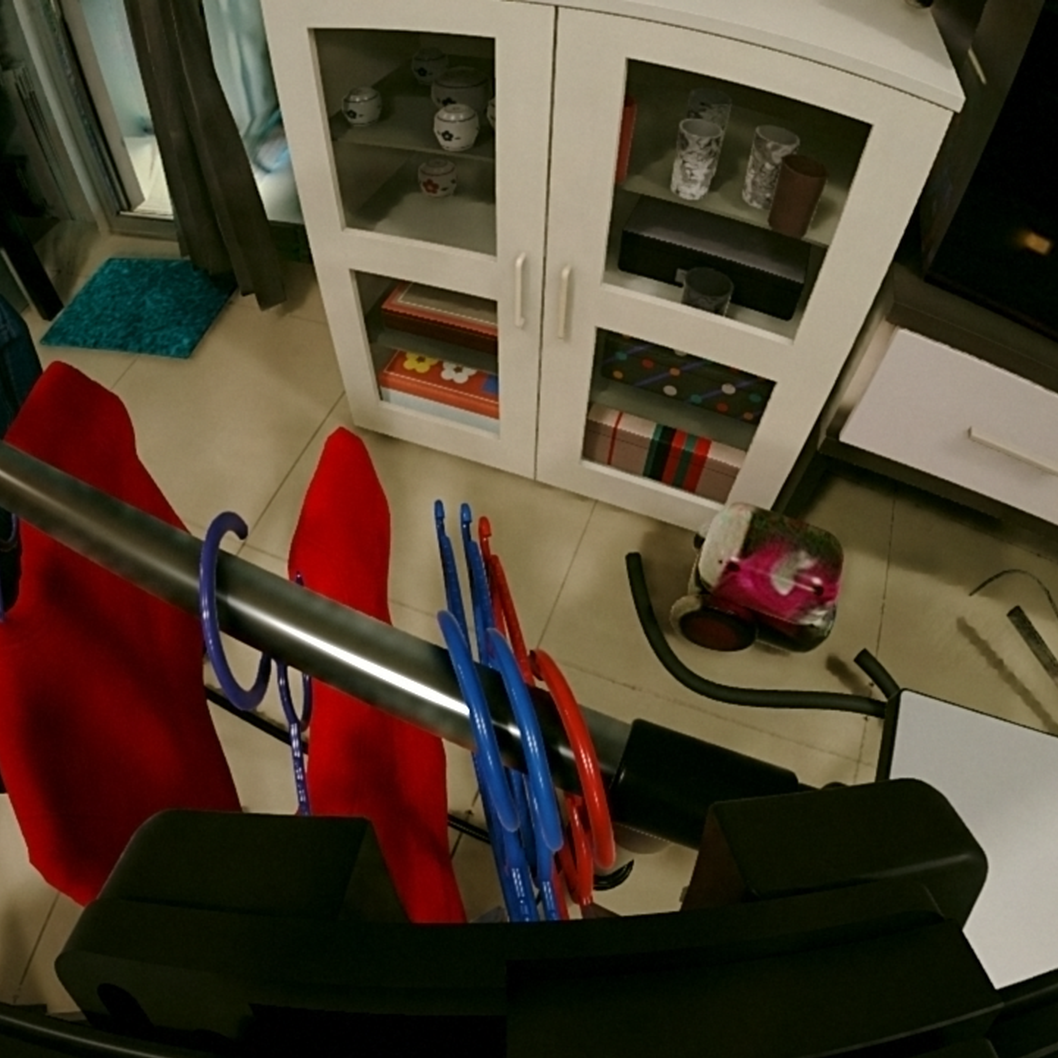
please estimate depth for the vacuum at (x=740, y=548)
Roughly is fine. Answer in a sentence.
The vacuum at (x=740, y=548) sits about 105 centimetres away.
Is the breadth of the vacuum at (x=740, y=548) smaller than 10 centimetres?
No.
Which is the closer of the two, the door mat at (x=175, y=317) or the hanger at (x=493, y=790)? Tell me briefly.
Going with the hanger.
